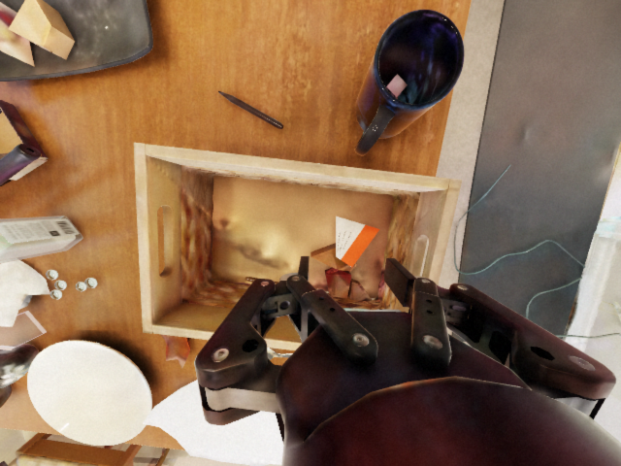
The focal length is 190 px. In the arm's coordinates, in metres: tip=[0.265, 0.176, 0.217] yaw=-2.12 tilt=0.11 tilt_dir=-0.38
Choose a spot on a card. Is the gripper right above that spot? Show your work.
Card: at (345, 235)
Going straight down, the gripper lands at: (332, 238)
Offset right in the image ~ 0.017 m
Offset up in the image ~ 0.008 m
Image right, in the arm's axes = (cos(yaw), sin(yaw)) = (cos(-2.12), sin(-2.12)) = (-0.522, -0.853)
Image up, in the arm's axes = (-sin(yaw), cos(yaw)) = (0.853, -0.522)
Move = offset right * image right + offset up * image up = 0.017 * (-0.522, -0.853) + 0.008 * (0.853, -0.522) = (-0.002, -0.019) m
Goal = tip + move = (0.265, 0.176) + (-0.002, -0.019) = (0.263, 0.157) m
Length of the move = sqrt((-0.002)**2 + (-0.019)**2) = 0.019 m
Lined up (within 0.02 m)? 0.019 < 0.02, so yes
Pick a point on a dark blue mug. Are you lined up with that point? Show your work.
Dark blue mug: at (412, 48)
Going straight down, the gripper lands at: (332, 238)
Offset right in the image ~ 0.072 m
Offset up in the image ~ 0.223 m
Image right, in the arm's axes = (cos(yaw), sin(yaw)) = (cos(-2.12), sin(-2.12)) = (-0.522, -0.853)
Image up, in the arm's axes = (-sin(yaw), cos(yaw)) = (0.853, -0.522)
Move = offset right * image right + offset up * image up = 0.072 * (-0.522, -0.853) + 0.223 * (0.853, -0.522) = (0.153, -0.178) m
Goal = tip + move = (0.265, 0.176) + (0.153, -0.178) = (0.418, -0.002) m
Length of the move = sqrt(0.153**2 + (-0.178)**2) = 0.235 m
Lined up (within 0.02 m)? 0.235 >= 0.02, so no
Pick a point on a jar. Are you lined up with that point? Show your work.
Jar: at (40, 242)
Going straight down, the gripper lands at: (332, 238)
Offset right in the image ~ -0.408 m
Offset up in the image ~ -0.008 m
Image right, in the arm's axes = (cos(yaw), sin(yaw)) = (cos(-2.12), sin(-2.12)) = (-0.522, -0.853)
Image up, in the arm's axes = (-sin(yaw), cos(yaw)) = (0.853, -0.522)
Move = offset right * image right + offset up * image up = -0.408 * (-0.522, -0.853) + (-0.008) * (0.853, -0.522) = (0.206, 0.352) m
Goal = tip + move = (0.265, 0.176) + (0.206, 0.352) = (0.471, 0.528) m
Length of the move = sqrt(0.206**2 + 0.352**2) = 0.408 m
Lined up (within 0.02 m)? 0.408 >= 0.02, so no
